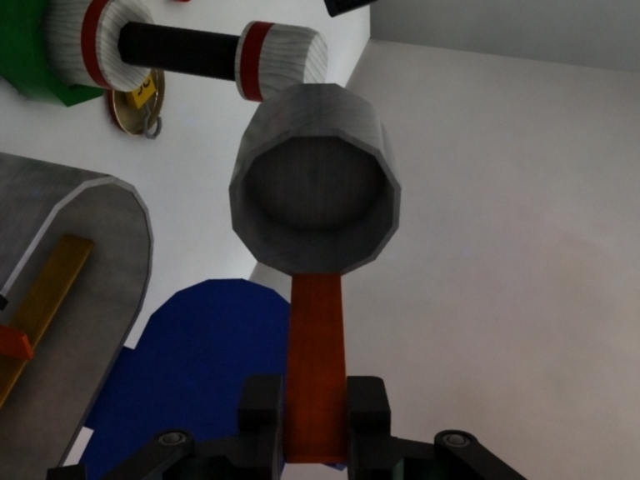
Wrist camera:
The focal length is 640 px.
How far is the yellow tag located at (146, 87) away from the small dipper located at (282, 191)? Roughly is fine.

I get 31 cm.

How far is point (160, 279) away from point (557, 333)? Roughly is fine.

I get 43 cm.

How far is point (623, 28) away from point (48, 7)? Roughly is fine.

I get 86 cm.

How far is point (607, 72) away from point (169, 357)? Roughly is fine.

I get 91 cm.

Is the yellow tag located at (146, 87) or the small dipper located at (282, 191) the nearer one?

Pretty sure it's the small dipper.

